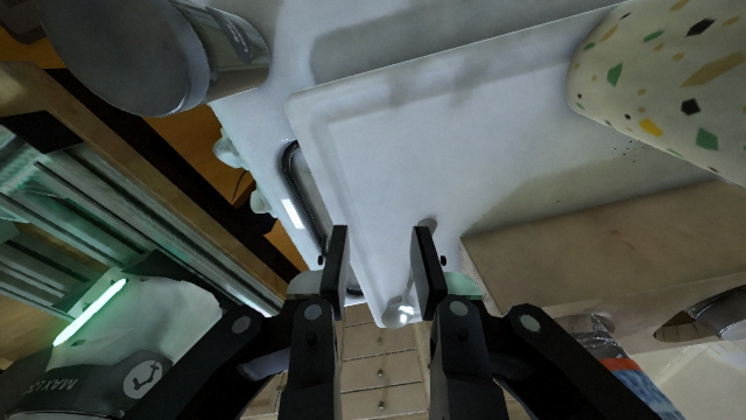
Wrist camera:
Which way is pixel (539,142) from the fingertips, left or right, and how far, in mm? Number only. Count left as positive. -117
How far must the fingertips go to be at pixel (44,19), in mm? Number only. 140
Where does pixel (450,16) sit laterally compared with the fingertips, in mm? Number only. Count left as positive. -49
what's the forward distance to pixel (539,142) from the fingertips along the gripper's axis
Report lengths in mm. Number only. 76
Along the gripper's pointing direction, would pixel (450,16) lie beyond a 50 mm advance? yes
